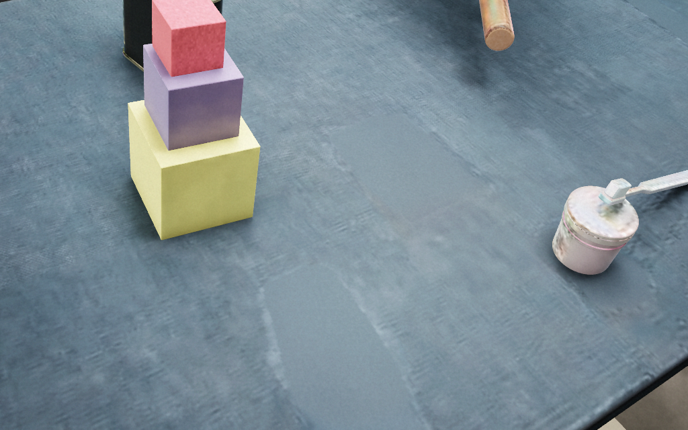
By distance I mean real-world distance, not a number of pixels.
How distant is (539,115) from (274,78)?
245mm

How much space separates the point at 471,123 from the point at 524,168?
2.64 inches

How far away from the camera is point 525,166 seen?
69.0 cm

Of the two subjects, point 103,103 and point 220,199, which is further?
point 103,103

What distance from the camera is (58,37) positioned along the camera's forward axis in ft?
2.34

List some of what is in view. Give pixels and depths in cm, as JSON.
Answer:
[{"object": "long-handled brush", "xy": [615, 189], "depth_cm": 57.7}, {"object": "wooden stick", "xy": [498, 31], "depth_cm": 71.5}, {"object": "lidded jar", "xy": [565, 239], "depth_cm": 60.1}, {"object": "yellow cube", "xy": [224, 176], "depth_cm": 55.2}, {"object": "pinkish-red cube", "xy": [183, 48], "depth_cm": 49.2}, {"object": "purple cube", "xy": [166, 101], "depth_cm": 50.5}]

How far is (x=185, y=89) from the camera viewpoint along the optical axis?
0.50 meters

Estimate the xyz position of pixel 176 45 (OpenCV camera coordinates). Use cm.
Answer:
(-10.2, -10.3, 48.8)

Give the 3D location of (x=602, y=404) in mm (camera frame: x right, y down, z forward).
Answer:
(170, 124, 529)

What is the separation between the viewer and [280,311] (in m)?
0.54

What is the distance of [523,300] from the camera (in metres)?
0.58

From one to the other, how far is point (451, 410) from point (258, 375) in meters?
0.12

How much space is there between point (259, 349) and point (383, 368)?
0.08 m

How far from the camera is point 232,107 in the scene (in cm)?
52.8

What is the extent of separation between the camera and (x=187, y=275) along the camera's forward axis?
54.9cm

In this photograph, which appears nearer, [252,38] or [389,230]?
[389,230]

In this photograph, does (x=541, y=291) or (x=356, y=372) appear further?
(x=541, y=291)

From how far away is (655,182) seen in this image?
0.65 m
